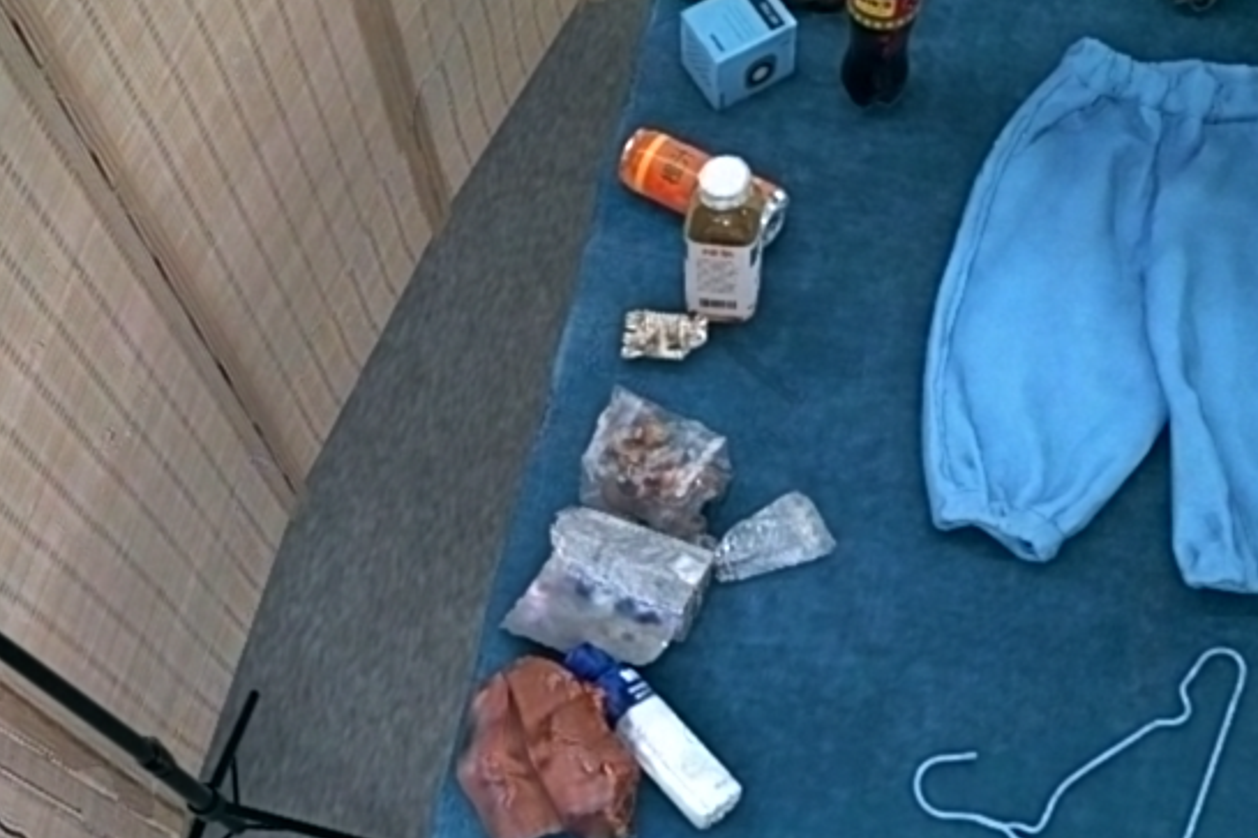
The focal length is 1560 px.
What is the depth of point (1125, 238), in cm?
136.4
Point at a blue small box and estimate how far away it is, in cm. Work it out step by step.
Position in the image: (739, 56)
Edge pixels: (688, 69), (789, 15)
Size in pixels = √((789 - 688)² + (69 - 15)²) = 115 px
Real size ≈ 10.9 cm
Distance = focal length · real size / size in pixels = 1560 · 10.9 / 115 = 147.9 cm
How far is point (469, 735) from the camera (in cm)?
129.3
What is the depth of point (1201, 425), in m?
1.246
